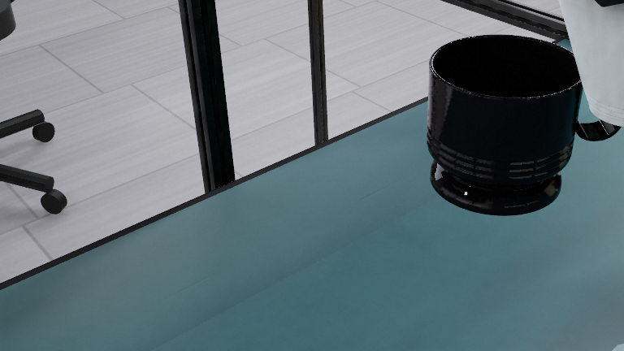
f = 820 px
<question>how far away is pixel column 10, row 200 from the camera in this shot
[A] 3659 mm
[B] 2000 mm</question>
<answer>B</answer>
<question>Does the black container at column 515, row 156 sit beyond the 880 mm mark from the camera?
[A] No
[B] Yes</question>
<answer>A</answer>
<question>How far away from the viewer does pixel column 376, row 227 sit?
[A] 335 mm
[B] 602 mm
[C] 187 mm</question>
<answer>B</answer>
